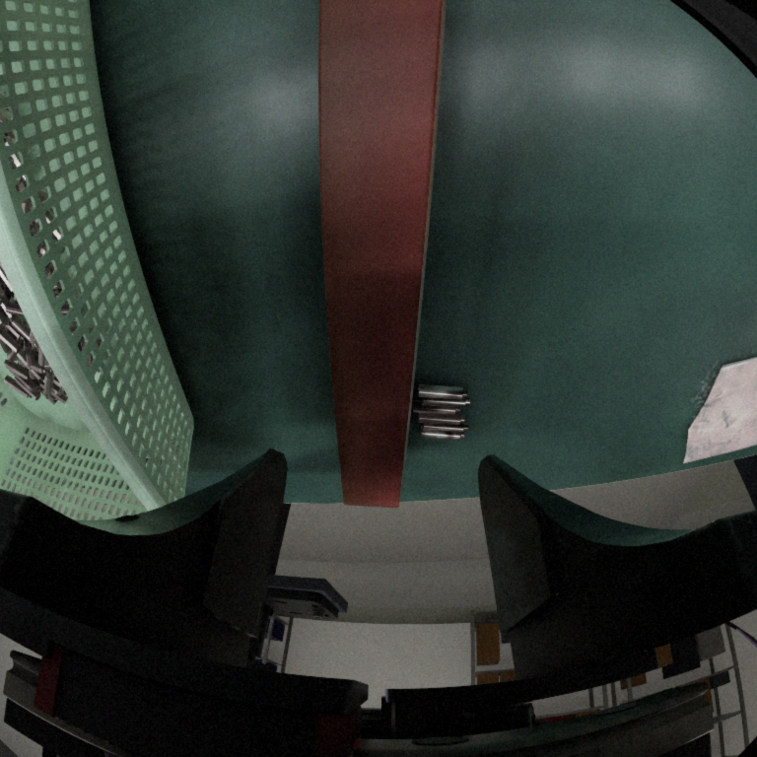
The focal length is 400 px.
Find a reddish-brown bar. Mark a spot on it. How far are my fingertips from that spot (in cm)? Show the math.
Where the fingertips would meet: at (380, 452), depth ≈ 14.1 cm
Reddish-brown bar: at (373, 88), depth ≈ 7.0 cm
Ahead = object depth - fingertip depth = 7.0 - 14.1 = -7.1 cm
Right of the fingertips ≈ 0.0 cm
Down from the fingertips ≈ -8.8 cm
Distance = sqrt(ahead^2 + right^2 + down^2) = sqrt((-7.1)^2 + 0.0^2 + (-8.8)^2) = 11.3 cm
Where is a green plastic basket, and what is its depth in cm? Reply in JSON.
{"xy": [110, 286], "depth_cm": 11.0}
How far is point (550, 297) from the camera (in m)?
0.140
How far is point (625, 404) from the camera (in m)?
0.175
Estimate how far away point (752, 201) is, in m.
0.100
